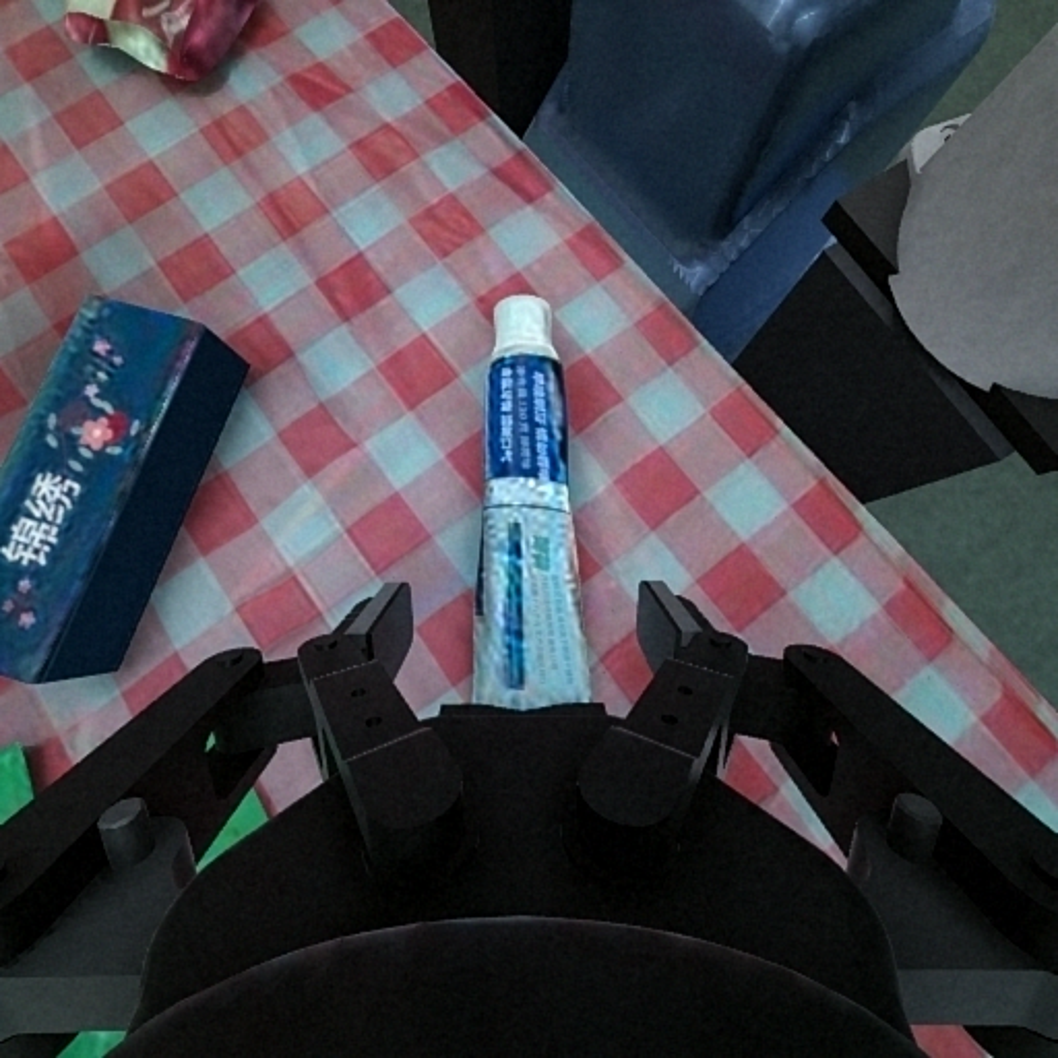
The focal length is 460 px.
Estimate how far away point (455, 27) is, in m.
0.454
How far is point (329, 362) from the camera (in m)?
0.237
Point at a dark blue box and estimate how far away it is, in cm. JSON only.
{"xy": [127, 399], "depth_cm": 19.3}
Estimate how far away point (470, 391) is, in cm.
23.4
